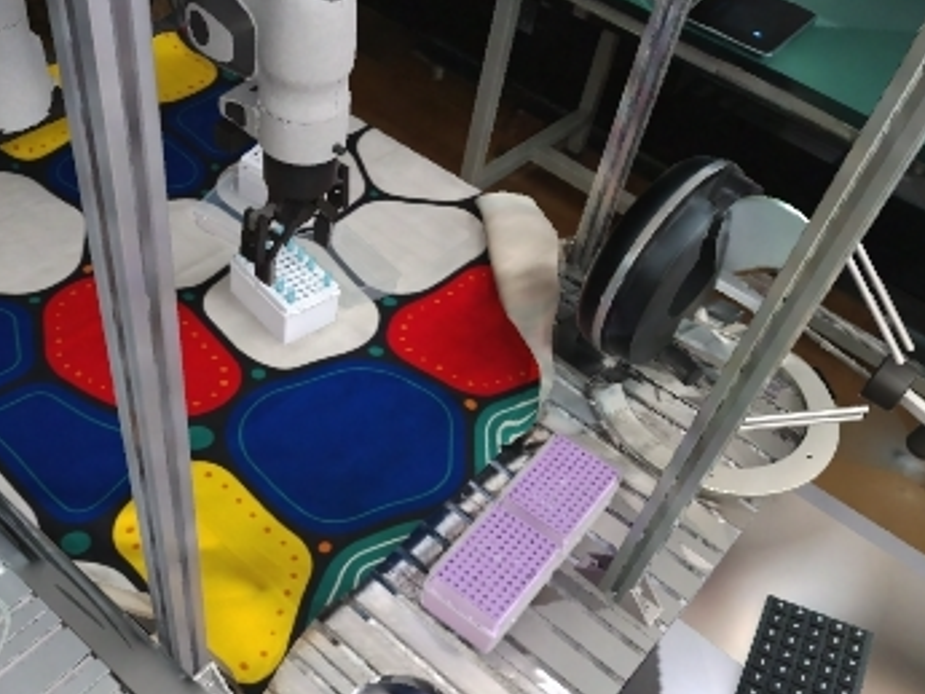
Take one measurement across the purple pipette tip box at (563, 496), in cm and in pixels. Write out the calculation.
True size ≈ 8.8 cm
Edges: (525, 465), (594, 522)
Apparent size = sqrt((594 - 525)^2 + (522 - 465)^2) = 89 px
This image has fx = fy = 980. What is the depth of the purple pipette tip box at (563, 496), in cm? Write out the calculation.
Distance = focal length * true size / apparent size = 980 * 8.8 / 89 = 96.9 cm
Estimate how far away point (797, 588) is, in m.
1.025
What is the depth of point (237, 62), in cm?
89.5
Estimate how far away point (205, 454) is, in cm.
105.2
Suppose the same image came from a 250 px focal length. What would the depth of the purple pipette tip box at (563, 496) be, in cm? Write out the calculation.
Distance = focal length * true size / apparent size = 250 * 8.8 / 89 = 24.7 cm
